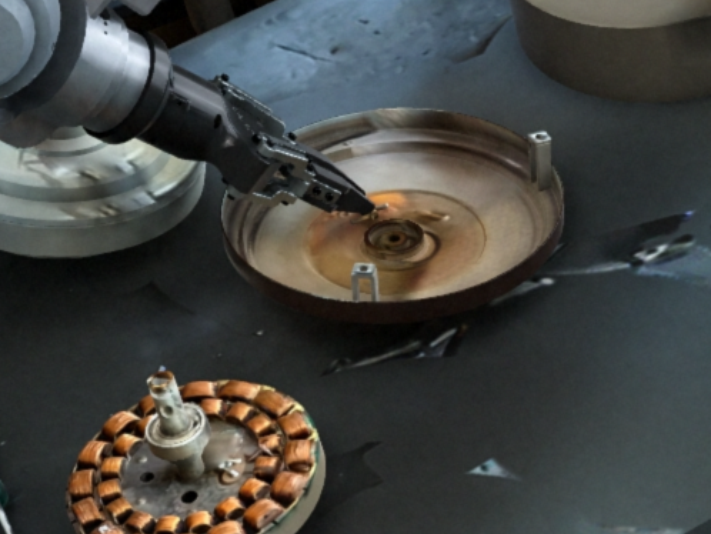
Operator: i need the depth for point (483, 360)
Robot: around 1.92 m
Operator: Compute the depth of point (24, 246) in camera coordinates.
Robot: around 2.01 m
Operator: Between point (340, 0) and point (610, 104), what's the distance?
Robot: around 0.24 m
Operator: What's the camera's distance to the large copper stator located at (154, 486)?
Robot: around 1.84 m
